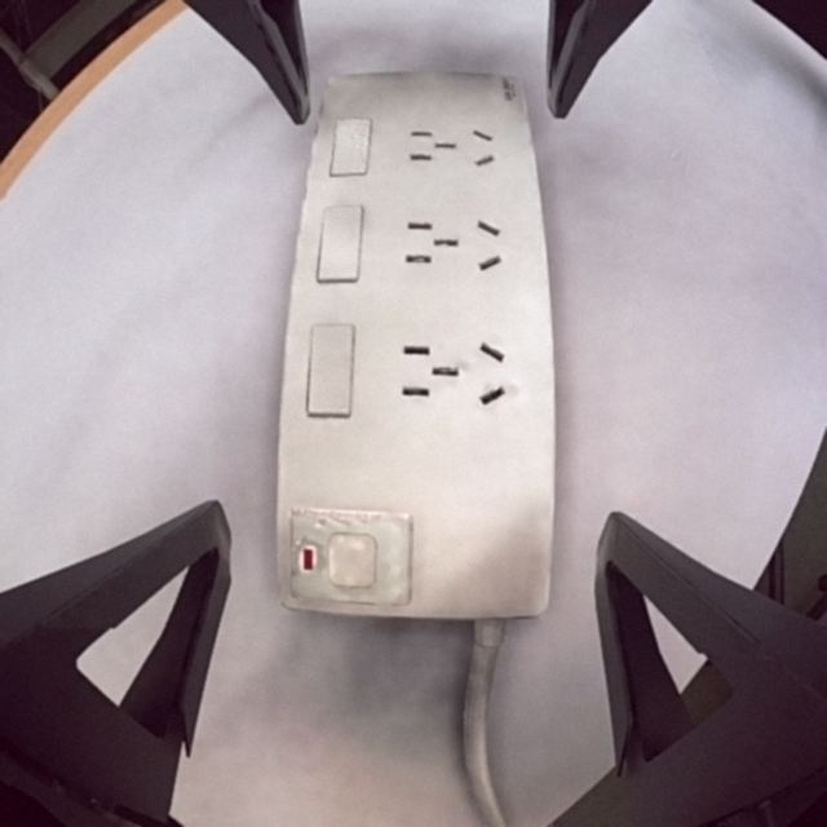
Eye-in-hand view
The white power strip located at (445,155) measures 3 inches across.
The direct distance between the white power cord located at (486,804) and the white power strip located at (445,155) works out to 10 inches.
